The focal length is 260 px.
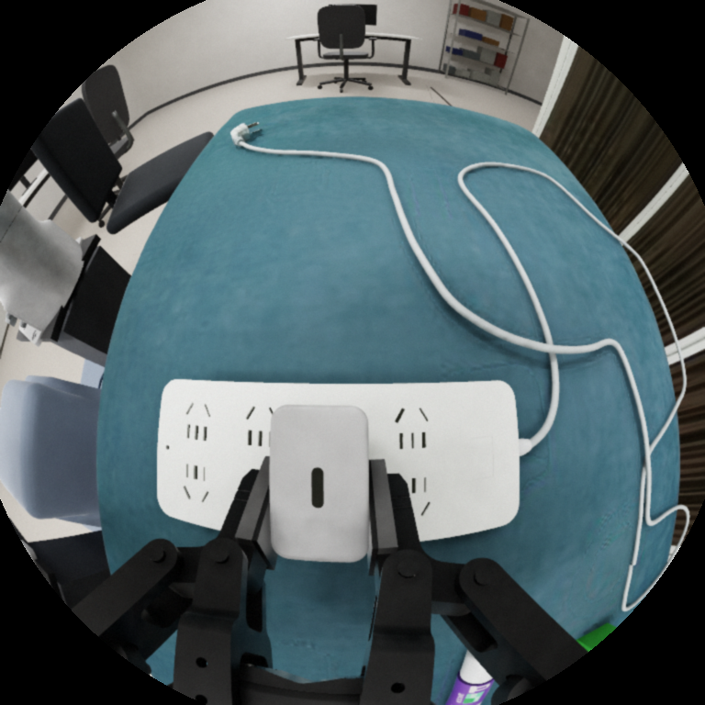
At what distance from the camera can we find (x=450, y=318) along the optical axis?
0.628 ft

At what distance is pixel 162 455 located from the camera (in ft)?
0.42

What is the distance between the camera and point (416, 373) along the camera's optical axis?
0.18 m

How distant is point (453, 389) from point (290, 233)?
0.19m

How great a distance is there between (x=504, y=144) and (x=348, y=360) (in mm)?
487

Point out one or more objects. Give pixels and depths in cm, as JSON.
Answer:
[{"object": "white adapter", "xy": [318, 495], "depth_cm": 6.7}, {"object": "office chair", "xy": [129, 202], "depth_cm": 55.8}, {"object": "power strip cord", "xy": [581, 207], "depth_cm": 25.8}]

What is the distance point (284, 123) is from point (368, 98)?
0.21m

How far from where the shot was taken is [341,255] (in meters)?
0.21

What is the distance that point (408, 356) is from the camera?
0.18m

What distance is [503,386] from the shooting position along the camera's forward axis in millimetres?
144

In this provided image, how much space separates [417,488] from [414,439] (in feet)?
0.09

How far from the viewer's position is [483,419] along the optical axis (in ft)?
0.45

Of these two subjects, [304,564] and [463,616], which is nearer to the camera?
[463,616]

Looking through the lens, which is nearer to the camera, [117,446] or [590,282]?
[117,446]

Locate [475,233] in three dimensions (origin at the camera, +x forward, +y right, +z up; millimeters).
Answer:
(223, 122, 118)

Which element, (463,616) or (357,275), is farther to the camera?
(357,275)

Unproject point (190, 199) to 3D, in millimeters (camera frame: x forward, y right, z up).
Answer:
(249, -205, 193)

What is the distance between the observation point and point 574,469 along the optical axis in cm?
14.9
